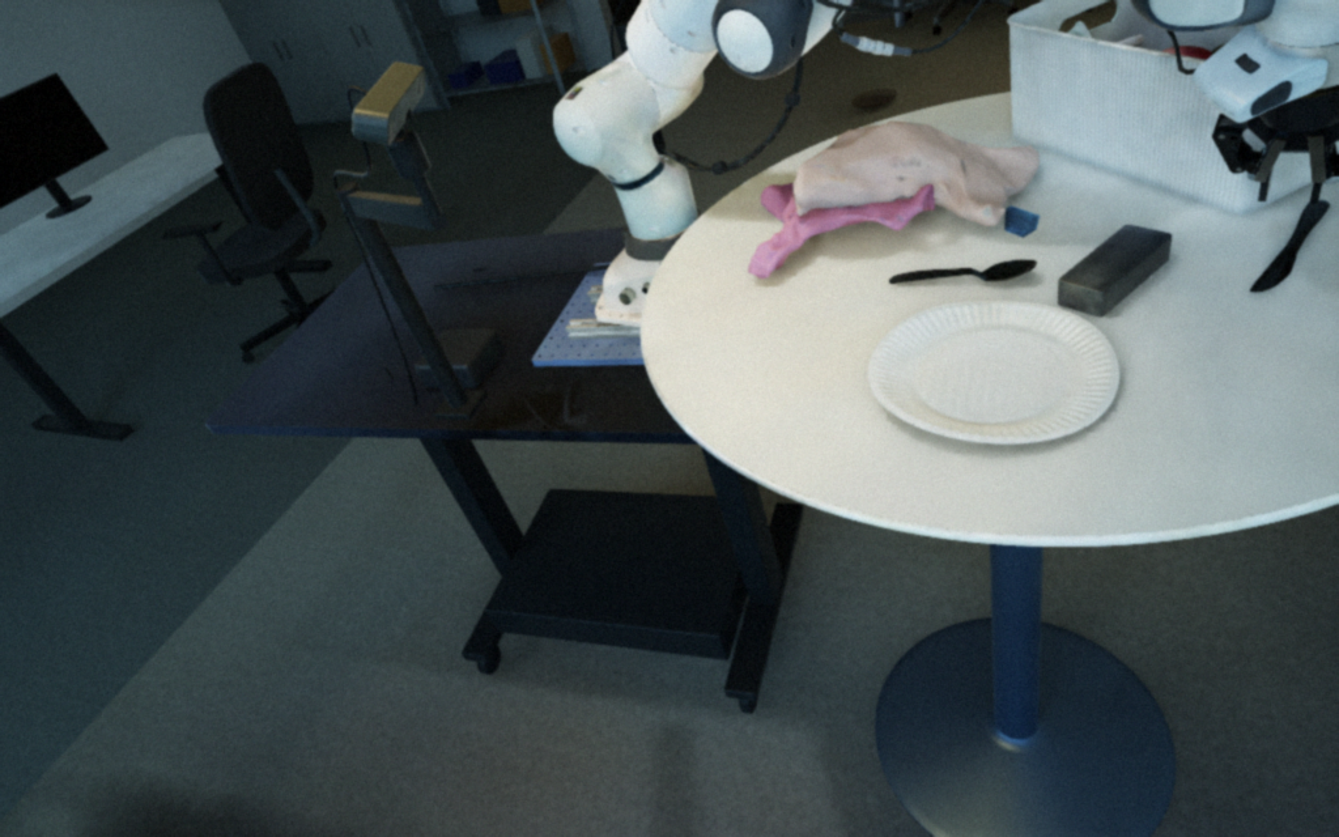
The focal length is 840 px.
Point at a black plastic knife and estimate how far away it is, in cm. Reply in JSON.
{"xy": [1314, 215], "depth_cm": 87.8}
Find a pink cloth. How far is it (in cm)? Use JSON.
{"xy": [796, 232], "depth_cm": 105.6}
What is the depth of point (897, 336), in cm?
88.0
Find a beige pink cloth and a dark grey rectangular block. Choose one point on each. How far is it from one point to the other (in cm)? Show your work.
Beige pink cloth: pixel (872, 175), depth ~ 105.8 cm
Dark grey rectangular block: pixel (1123, 263), depth ~ 85.4 cm
Offset across the image ~ 25.3 cm
Depth offset = 105.8 - 85.4 = 20.4 cm
Distance = sqrt(offset across the image**2 + depth offset**2) = sqrt(25.3**2 + 20.4**2) = 32.5 cm
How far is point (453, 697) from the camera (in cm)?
207.5
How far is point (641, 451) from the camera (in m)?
2.61
